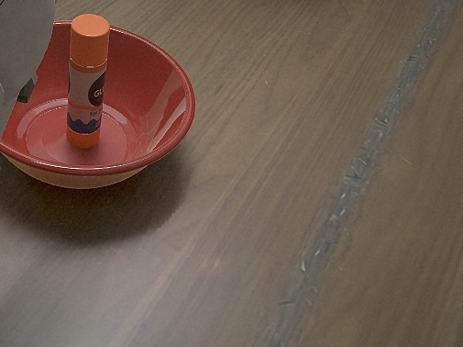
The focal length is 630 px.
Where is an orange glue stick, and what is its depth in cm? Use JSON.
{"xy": [78, 116], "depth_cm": 45.0}
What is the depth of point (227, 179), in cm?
47.4
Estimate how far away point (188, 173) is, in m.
0.472
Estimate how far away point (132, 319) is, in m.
0.381
